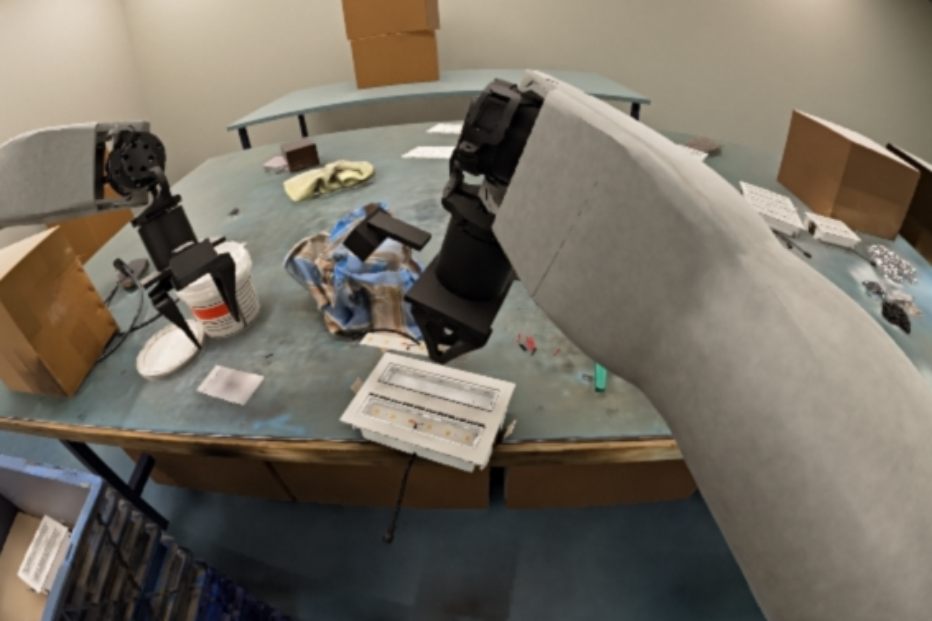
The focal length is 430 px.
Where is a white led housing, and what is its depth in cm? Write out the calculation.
Pixel: (432, 407)
Edge pixels: (354, 385), (510, 433)
Apparent size = sqrt((510 - 354)^2 + (433 - 385)^2) = 163 px
Actual size ≈ 17.7 cm
Distance from the camera = focal length * actual size / apparent size = 430 * 17.7 / 163 = 46.7 cm
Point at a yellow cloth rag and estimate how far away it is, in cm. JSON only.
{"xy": [297, 188], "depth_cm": 94.0}
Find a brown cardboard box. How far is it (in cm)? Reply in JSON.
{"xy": [13, 310], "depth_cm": 41.1}
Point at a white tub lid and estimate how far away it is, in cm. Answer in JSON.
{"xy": [175, 348], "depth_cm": 58.5}
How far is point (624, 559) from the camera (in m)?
1.06
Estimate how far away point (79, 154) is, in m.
0.27
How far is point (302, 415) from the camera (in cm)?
48.2
